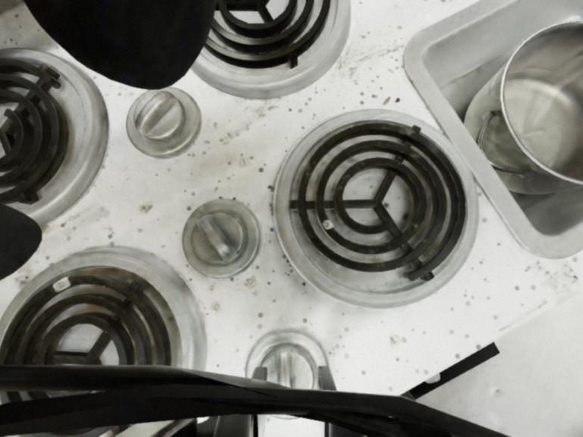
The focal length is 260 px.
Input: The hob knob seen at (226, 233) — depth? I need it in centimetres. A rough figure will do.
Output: about 17 cm
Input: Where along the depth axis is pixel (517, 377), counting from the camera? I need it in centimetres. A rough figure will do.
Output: about 67 cm
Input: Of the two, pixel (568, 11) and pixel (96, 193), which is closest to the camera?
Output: pixel (96, 193)
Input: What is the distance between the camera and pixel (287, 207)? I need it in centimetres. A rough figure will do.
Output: about 17 cm
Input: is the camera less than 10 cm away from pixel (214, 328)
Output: nope
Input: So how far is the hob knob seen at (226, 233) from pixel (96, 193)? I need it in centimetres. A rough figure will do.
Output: about 10 cm
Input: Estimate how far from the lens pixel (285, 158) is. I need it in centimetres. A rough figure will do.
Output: about 18 cm
